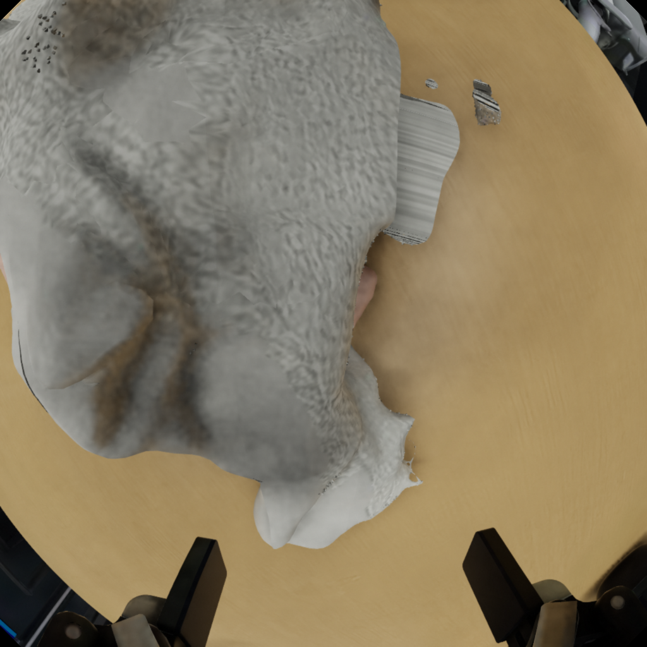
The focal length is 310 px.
| estimated depth of the point at [413, 230] | 10.8 cm |
| the point at [230, 572] vs the point at [458, 280] farther | the point at [230, 572] |
| the point at [327, 314] observed depth | 8.0 cm |
| Distance (the point at [458, 280], the point at [413, 230]) | 6.1 cm |
| depth reading for the point at [466, 415] | 16.5 cm |
| the point at [462, 388] vs the point at [431, 589] nearer | the point at [462, 388] |
| the point at [466, 415] / the point at [462, 388] distance | 1.9 cm |
| distance between the point at [431, 589] and the point at [327, 314] | 28.7 cm |
